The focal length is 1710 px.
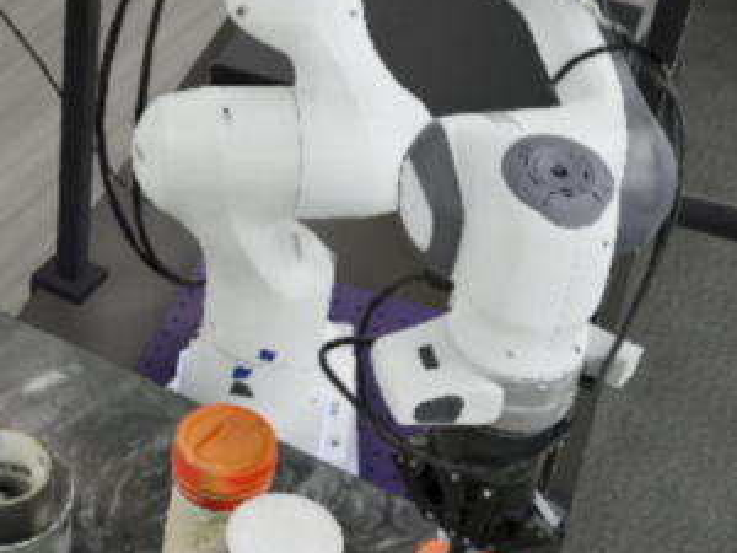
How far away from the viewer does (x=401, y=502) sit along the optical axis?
4.686 ft

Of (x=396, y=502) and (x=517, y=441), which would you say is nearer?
(x=517, y=441)

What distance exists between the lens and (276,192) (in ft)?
4.55

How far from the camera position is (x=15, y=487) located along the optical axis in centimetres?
133.0

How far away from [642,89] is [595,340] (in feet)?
0.94

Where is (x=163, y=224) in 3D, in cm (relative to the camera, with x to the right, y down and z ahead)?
(-23.6, -5.9, 196.3)

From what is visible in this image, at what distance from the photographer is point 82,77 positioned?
1.68 m

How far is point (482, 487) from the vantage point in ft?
3.84

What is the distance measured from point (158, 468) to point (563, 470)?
499 millimetres

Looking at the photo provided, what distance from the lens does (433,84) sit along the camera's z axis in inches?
82.77

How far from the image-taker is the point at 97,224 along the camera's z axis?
194.6cm

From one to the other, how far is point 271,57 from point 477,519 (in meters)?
1.03

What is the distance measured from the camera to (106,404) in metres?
1.47

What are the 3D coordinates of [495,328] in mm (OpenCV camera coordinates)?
(77, 32, 1061)

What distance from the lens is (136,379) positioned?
1.49 metres

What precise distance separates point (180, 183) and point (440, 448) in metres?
0.35

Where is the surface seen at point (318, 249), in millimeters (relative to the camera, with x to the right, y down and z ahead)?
(-44, -24, 1498)

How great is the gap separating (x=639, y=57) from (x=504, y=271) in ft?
0.72

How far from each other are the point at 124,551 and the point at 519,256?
48.6cm
